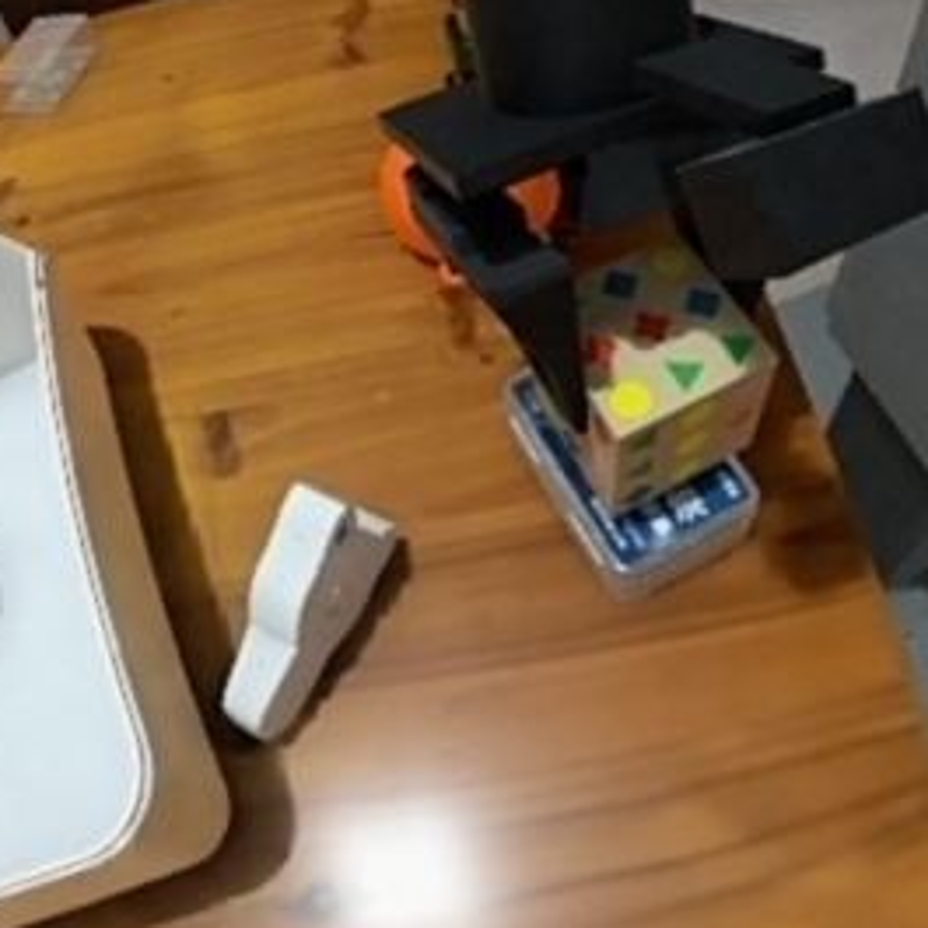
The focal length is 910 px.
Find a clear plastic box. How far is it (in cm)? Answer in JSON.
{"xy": [40, 57], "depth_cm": 45.2}
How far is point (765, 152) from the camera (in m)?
0.145
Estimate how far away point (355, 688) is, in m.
0.300
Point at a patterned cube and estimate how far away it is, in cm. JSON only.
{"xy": [681, 344], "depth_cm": 26.5}
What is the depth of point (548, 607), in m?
0.318
